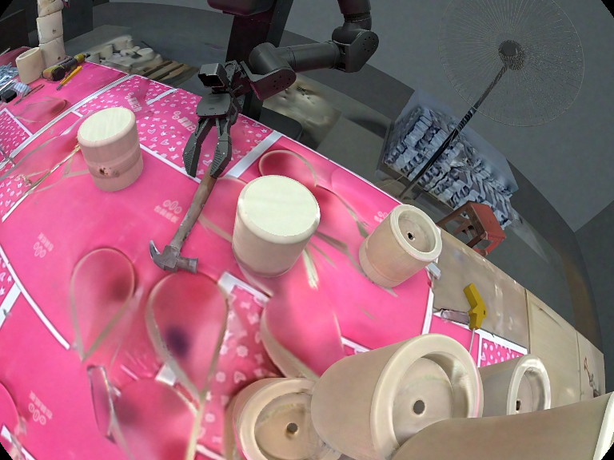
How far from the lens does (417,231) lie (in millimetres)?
474

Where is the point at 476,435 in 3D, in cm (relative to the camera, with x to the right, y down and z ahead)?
(9.1, 11.0, 8.5)

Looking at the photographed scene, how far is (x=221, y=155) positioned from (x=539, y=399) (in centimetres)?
66.3

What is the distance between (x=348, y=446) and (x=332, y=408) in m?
0.038

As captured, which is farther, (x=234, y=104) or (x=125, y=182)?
(x=234, y=104)

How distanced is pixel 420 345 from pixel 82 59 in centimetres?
139.2

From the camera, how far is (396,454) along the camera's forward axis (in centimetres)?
11.2

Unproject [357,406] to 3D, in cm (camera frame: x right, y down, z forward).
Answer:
(3.6, 12.7, 15.1)

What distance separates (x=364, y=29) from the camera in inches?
20.36

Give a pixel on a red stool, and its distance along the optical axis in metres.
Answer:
[478,220], 1.285 metres

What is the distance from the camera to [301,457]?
214 millimetres

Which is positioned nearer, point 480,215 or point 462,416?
point 462,416

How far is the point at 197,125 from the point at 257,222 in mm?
314

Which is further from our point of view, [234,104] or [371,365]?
[234,104]

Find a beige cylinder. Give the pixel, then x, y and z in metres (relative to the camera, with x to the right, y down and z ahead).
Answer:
[408, 239], at (0.187, 0.018, 0.451)

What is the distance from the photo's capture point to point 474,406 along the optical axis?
151 mm

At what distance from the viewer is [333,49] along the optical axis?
1.795ft

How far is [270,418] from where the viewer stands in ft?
0.764

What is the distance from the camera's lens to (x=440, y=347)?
0.570ft
